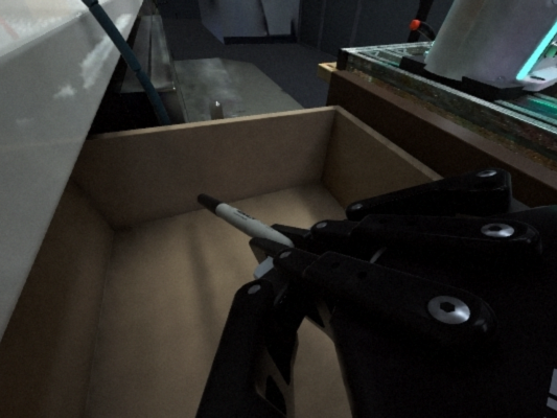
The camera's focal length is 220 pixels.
Which is the far one, the surface at <24, 108> or the power cord at <110, 28>? Answer in a sentence. Of the pair the surface at <24, 108> and the power cord at <110, 28>, the one farther out is the power cord at <110, 28>.
Which object, the grey pen at <267, 232> or the surface at <103, 251>, has more distance to the camera? Answer in a sentence. Of the grey pen at <267, 232> and the surface at <103, 251>, the more remote from the camera is the surface at <103, 251>.
What depth would a depth sensor at the camera report for the surface at <20, 118> in inches? Answer in a sentence. The estimated depth of the surface at <20, 118> from the camera is 2.9 inches.
